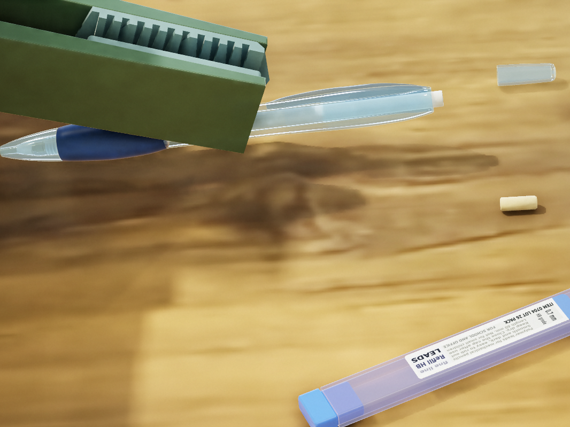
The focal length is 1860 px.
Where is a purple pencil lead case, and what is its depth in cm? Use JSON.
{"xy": [429, 374], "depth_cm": 43.9}
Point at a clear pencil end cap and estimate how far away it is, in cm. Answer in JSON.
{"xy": [541, 74], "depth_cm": 52.0}
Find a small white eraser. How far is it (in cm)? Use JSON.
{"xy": [512, 205], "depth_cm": 48.4}
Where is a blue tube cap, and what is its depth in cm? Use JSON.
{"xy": [315, 412], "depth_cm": 43.3}
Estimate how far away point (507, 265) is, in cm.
47.2
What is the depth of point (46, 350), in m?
0.46
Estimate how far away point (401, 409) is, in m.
0.44
